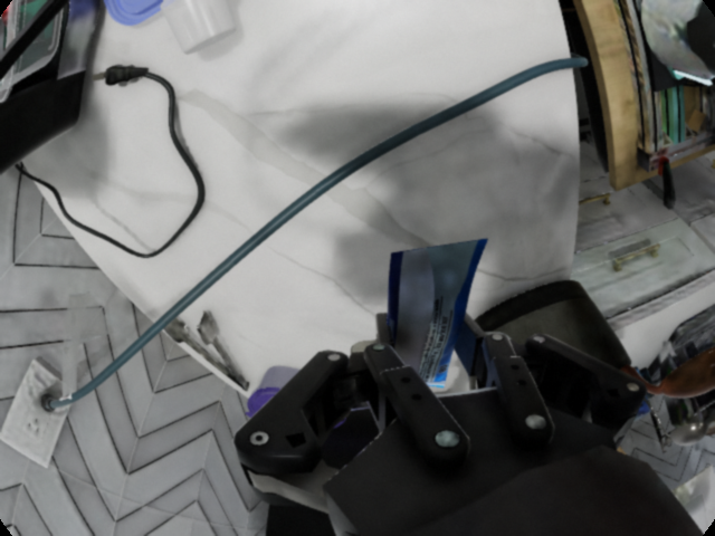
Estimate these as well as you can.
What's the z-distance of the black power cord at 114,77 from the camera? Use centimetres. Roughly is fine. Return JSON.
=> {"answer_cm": 16}
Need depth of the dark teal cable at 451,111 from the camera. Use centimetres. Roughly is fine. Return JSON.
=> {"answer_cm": 18}
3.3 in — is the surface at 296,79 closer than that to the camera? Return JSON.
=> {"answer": false}
